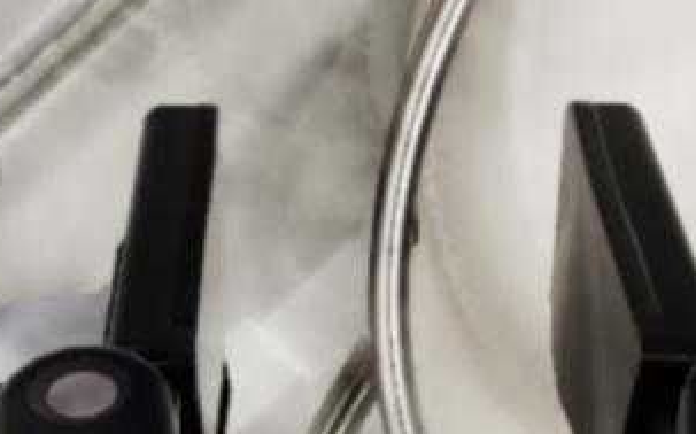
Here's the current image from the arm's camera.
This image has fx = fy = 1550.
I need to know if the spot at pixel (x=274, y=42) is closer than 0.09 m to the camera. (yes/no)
No
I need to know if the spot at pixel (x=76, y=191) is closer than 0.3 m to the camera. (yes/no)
Yes
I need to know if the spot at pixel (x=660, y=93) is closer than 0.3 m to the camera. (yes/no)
Yes
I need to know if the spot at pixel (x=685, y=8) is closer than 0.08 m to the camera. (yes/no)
No
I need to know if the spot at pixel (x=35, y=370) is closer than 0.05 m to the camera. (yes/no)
No
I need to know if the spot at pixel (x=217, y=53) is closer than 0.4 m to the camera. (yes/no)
Yes
